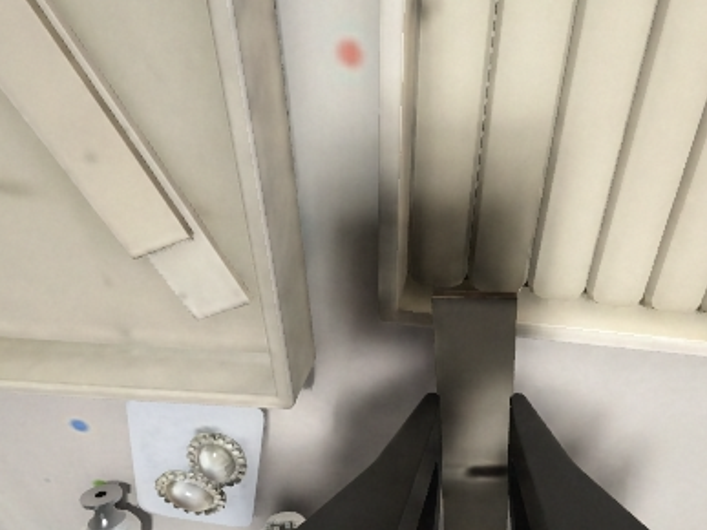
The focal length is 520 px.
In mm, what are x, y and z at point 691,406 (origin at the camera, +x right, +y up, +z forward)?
(106, -44, 140)

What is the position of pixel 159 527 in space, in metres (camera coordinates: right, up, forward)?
(-0.072, -0.104, 0.215)

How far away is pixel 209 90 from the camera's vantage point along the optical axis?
13.1cm

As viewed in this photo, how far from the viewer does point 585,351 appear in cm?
14.1

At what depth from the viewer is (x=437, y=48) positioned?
0.349 ft

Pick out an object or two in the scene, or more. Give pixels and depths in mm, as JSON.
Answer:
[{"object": "long beige divider", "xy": [198, 254], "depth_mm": 145}, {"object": "medium beige divider", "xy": [466, 339], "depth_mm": 100}]

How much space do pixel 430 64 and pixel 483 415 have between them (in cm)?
7.1

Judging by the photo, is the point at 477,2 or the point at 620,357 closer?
the point at 477,2

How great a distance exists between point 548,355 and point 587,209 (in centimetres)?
5.2

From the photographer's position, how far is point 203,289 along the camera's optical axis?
0.150m

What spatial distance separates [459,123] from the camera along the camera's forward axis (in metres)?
0.111

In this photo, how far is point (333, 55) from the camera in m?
0.126

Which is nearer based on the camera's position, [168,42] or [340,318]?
[168,42]

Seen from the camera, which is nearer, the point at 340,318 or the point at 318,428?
the point at 340,318

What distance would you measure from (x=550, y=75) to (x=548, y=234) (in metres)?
0.033

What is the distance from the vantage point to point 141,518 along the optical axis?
8.44 inches

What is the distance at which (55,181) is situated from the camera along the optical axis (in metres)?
0.149
